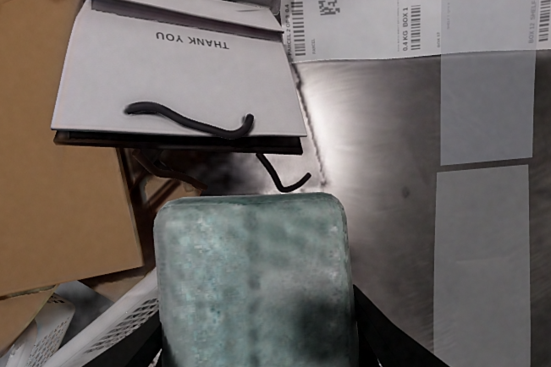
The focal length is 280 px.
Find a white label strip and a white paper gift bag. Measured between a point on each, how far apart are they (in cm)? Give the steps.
White label strip: at (404, 8), depth ≈ 32.3 cm
White paper gift bag: at (214, 95), depth ≈ 21.5 cm
Difference across the image ≈ 24.1 cm
Depth difference = 32.3 - 21.5 = 10.8 cm
Straight-line distance = sqrt(difference across the image^2 + depth difference^2) = sqrt(24.1^2 + 10.8^2) = 26.4 cm
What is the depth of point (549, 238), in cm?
31.8
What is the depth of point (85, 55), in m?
0.201
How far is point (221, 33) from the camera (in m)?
0.255
